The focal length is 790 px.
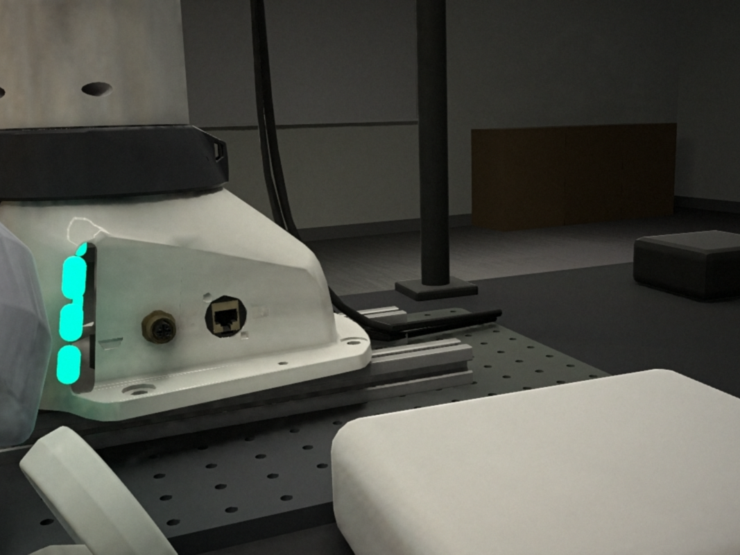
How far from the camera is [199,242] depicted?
42.1 centimetres

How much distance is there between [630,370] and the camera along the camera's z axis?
0.557 meters

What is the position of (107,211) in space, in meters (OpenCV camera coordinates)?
(-0.133, -0.033, 0.404)

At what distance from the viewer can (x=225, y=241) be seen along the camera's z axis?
429 mm

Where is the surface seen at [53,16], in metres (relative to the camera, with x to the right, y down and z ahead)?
(-0.152, -0.126, 0.385)

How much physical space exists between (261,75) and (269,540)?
1.060ft

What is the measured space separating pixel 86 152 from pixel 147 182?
3.2 cm

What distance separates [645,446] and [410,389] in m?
0.211

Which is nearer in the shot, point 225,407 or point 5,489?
point 5,489

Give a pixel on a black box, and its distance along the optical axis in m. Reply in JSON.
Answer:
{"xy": [678, 261], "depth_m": 0.768}

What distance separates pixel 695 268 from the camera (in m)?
0.746

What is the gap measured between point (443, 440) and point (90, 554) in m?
0.134

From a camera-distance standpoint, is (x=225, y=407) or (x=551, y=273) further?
(x=551, y=273)

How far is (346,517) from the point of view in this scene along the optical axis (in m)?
0.320

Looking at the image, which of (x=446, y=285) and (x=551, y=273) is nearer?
(x=446, y=285)

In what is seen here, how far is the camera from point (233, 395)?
0.415 metres

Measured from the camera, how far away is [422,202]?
0.803 metres

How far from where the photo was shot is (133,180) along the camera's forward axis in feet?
1.332
